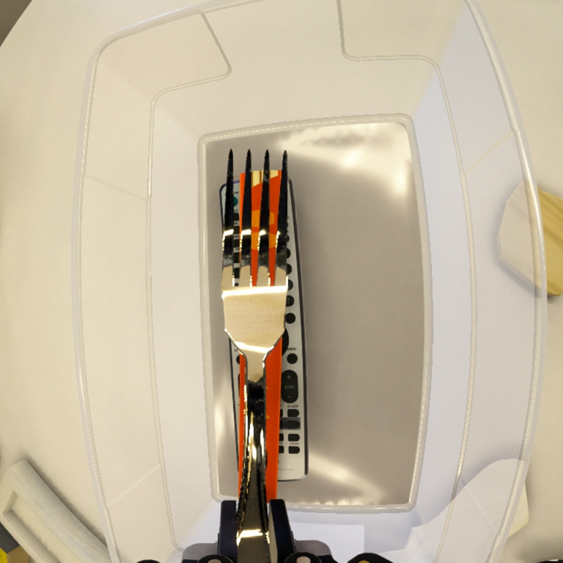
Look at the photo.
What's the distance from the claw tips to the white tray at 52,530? 298 mm
